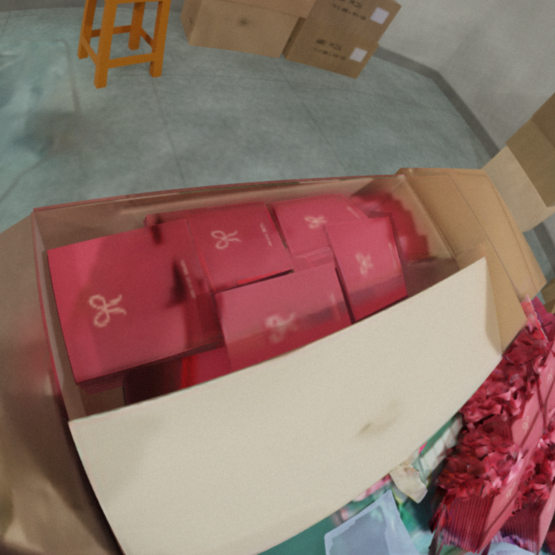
**Question:** does the camera sit more than 57 cm from point column 258, row 534
**Answer:** No.

**Question:** Are the camera and point column 226, row 391 separated by more than 20 cm?
**Answer:** Yes.

**Question:** Which sits closer to the camera, point column 372, row 242 or the open cardboard box seen at column 246, row 470, in this frame?
**Answer:** open cardboard box seen at column 246, row 470

**Question:** Tell me the distance from the viewpoint to point column 101, row 545. Report lengths in centimetres. A rough figure will do. Leave out the unit.
**Answer:** 20

**Question:** In terms of distance from the camera, does point column 208, row 297 exceed point column 393, row 270?
**Answer:** No.

